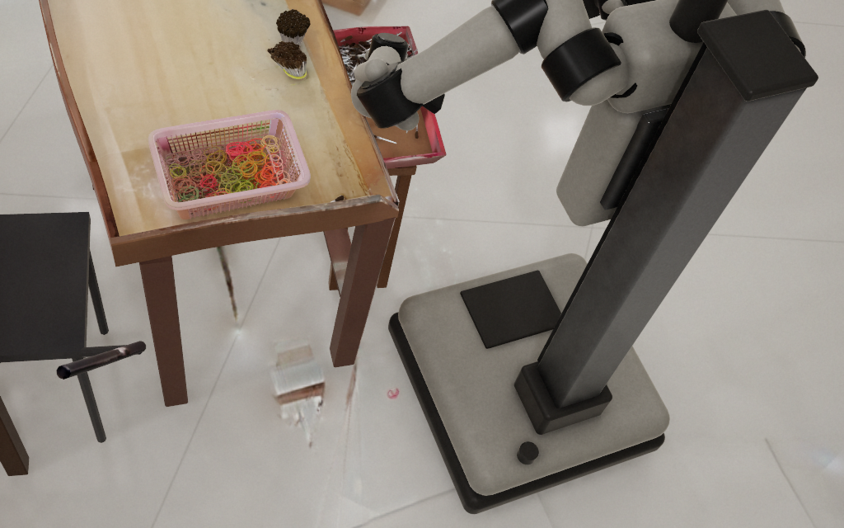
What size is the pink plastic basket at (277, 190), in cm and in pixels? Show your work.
Physical span ≈ 23.8 cm
Edges: (157, 177), (300, 147)
Apparent span = √((300 − 157)² + (177 − 147)²) = 146 px
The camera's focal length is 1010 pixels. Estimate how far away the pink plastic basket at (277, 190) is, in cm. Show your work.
Depth = focal length × physical span / apparent span = 1010 × 23.8 / 146 = 164.6 cm
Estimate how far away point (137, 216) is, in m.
1.647
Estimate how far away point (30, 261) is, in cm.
186.2
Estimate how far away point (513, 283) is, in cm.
228.1
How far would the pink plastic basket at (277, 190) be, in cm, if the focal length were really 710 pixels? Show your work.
Depth = focal length × physical span / apparent span = 710 × 23.8 / 146 = 115.7 cm
